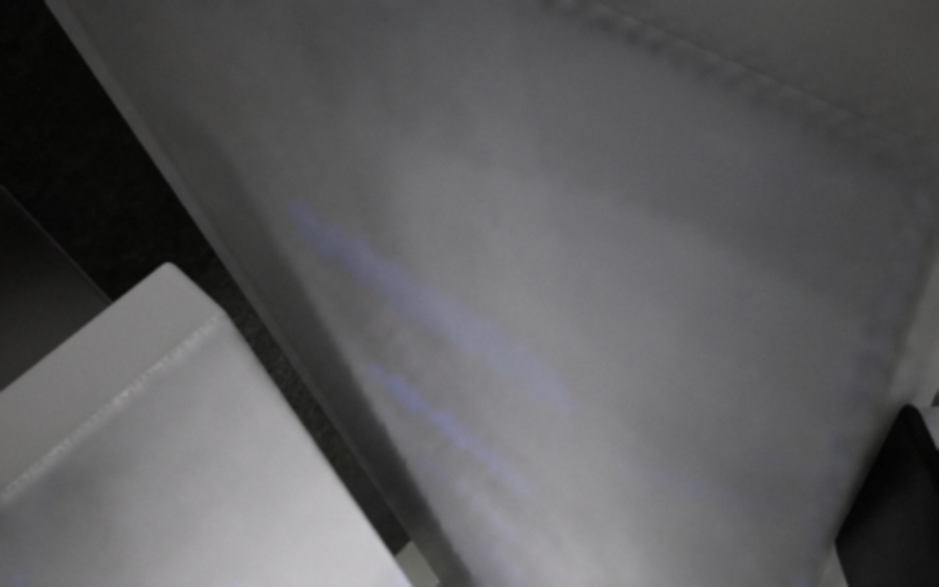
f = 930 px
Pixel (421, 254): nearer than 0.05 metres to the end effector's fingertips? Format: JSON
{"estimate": true}

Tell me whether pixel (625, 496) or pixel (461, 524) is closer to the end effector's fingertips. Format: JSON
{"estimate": "pixel (625, 496)"}

